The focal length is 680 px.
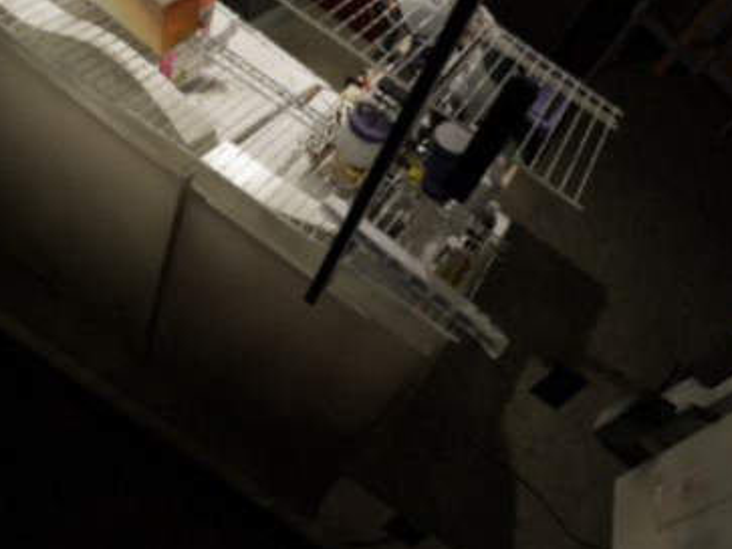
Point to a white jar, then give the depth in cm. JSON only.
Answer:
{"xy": [347, 140], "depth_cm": 133.6}

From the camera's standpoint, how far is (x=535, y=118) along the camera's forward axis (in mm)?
2257

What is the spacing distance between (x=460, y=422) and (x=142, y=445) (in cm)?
114.9

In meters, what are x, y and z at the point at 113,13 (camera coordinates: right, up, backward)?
(-0.484, 0.503, -1.343)

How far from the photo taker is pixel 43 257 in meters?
2.226

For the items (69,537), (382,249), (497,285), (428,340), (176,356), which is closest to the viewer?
(382,249)

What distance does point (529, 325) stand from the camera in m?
3.016

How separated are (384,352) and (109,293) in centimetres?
97.1

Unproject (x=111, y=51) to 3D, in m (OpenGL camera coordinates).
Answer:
(-0.556, 0.489, -1.531)

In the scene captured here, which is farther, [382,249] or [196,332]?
[196,332]

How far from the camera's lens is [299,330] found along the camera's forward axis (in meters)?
1.759

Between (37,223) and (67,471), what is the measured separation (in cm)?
75.2

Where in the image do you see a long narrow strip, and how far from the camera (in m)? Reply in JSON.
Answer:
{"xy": [388, 251], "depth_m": 1.225}

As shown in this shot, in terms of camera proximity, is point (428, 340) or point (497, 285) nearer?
point (428, 340)

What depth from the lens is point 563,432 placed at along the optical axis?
273.8 cm

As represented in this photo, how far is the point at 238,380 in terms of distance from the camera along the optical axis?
205.9 centimetres

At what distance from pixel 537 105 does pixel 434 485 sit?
4.498 feet

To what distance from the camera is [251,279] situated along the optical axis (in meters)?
1.733

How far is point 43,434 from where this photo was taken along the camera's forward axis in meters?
1.881
